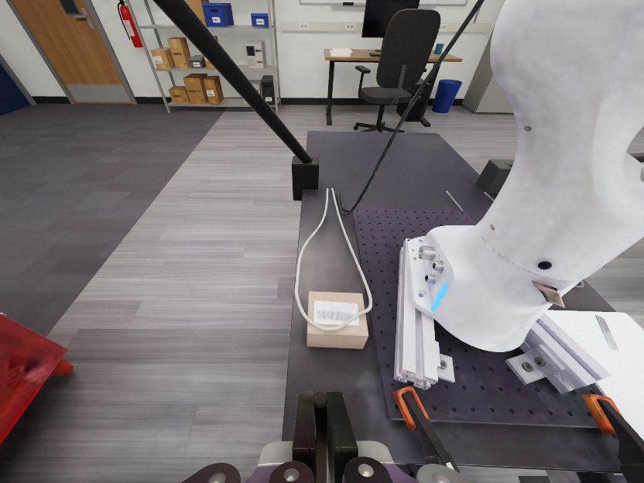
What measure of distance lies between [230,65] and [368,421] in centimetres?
54.5

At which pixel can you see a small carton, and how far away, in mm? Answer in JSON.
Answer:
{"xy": [329, 310], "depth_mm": 376}

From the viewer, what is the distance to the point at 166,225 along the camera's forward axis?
1578 mm

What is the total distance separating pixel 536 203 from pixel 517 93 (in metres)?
0.098

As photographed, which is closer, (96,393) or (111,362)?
(96,393)

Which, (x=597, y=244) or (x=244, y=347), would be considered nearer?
(x=597, y=244)

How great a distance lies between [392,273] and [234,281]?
1.054 m

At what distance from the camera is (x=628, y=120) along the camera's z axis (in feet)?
0.563

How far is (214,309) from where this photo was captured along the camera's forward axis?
1.171 m

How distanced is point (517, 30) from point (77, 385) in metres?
1.557

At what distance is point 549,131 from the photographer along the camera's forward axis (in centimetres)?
19.8

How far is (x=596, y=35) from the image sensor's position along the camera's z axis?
0.154 meters

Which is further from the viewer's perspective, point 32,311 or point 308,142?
point 32,311

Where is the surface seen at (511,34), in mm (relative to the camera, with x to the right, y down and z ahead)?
(136, -152, 179)

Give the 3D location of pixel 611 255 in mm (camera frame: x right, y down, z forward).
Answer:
(255, 12, 229)

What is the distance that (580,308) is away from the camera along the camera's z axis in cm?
47.5

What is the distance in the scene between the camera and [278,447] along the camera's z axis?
77 millimetres

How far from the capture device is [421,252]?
41.0 centimetres
